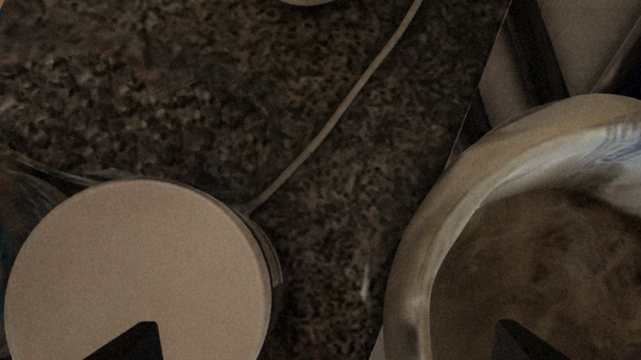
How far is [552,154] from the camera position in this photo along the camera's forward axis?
29.1cm

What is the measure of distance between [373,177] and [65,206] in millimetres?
160

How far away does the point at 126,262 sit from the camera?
8.81 inches

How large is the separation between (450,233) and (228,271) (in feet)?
0.356

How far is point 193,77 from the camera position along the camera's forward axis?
0.341 meters

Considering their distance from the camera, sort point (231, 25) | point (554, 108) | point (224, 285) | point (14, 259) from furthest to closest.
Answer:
point (231, 25)
point (554, 108)
point (14, 259)
point (224, 285)

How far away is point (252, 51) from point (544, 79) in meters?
0.236

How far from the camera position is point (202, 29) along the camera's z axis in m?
0.345

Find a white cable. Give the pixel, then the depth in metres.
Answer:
(405, 21), 0.335 metres

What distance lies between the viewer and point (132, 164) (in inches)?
13.26

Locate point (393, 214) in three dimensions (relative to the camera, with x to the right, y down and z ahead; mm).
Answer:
(39, 18, 330)

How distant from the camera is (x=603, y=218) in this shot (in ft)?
1.156

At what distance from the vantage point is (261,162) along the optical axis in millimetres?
335

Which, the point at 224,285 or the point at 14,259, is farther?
the point at 14,259

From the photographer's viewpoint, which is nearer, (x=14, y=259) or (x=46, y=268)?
(x=46, y=268)

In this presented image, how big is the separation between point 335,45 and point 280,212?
0.096m

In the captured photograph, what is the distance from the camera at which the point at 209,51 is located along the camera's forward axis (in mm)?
343

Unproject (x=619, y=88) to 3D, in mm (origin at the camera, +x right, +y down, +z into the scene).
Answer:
(204, -63, 419)
